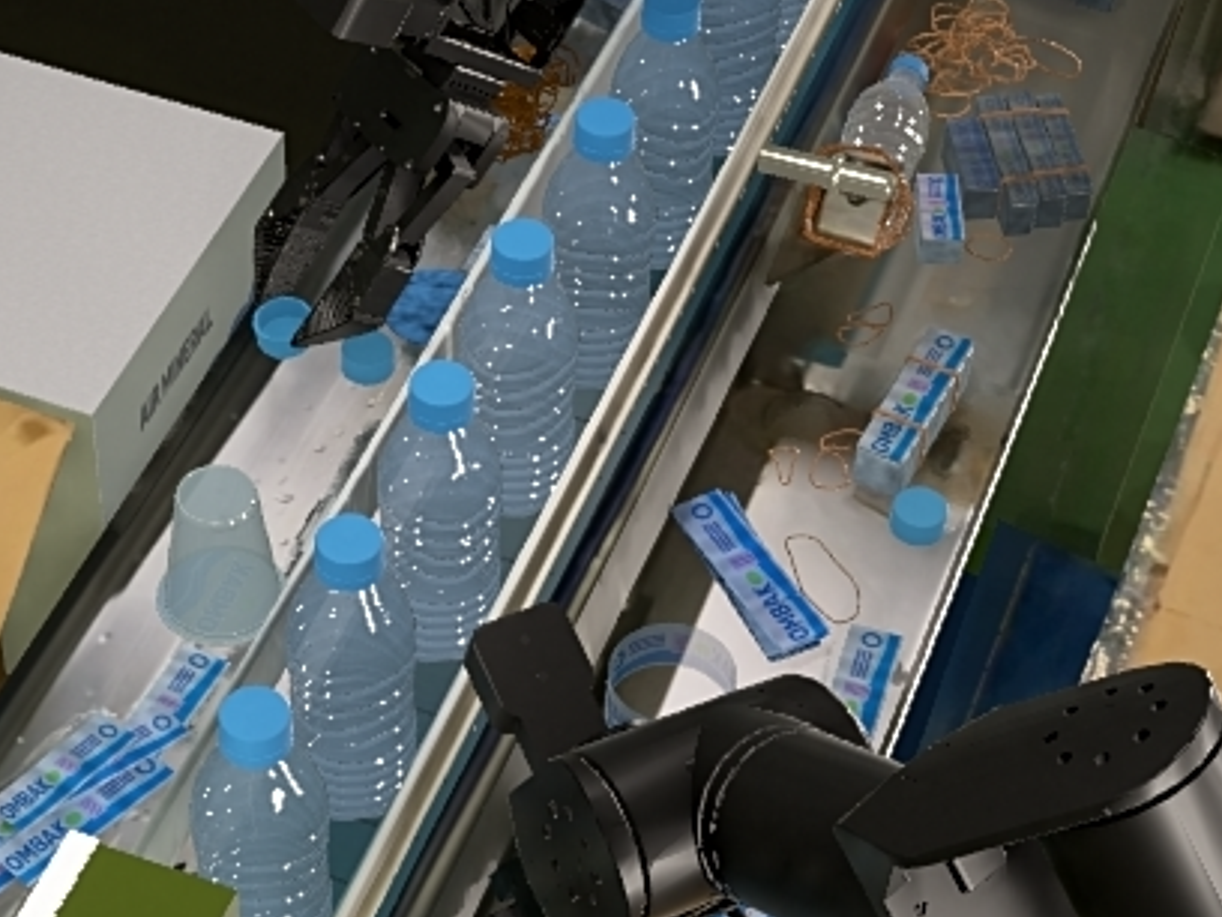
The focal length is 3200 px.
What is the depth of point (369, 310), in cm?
175.5
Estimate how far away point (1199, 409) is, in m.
2.110
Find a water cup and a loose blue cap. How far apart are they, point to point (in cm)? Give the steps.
Water cup: at (229, 564), depth ≈ 175.0 cm
Loose blue cap: at (906, 522), depth ≈ 184.5 cm
Gap in the image plane ≈ 38.1 cm
Depth gap = 184.5 - 175.0 = 9.5 cm
Straight-line distance = √(gap in the image plane² + depth gap²) = √(38.1² + 9.5²) = 39.3 cm
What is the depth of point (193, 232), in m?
1.853
